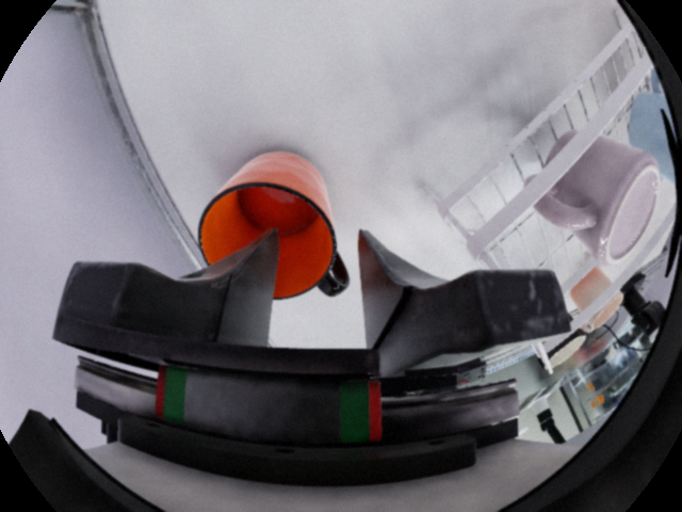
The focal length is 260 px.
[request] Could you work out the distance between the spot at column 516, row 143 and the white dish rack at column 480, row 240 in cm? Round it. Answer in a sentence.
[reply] As the crow flies, the spot at column 516, row 143 to the white dish rack at column 480, row 240 is 9 cm.
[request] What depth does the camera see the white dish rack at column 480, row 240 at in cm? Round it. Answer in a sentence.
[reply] Looking through the camera, the white dish rack at column 480, row 240 is about 15 cm away.
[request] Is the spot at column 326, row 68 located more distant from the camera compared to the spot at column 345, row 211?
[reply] no
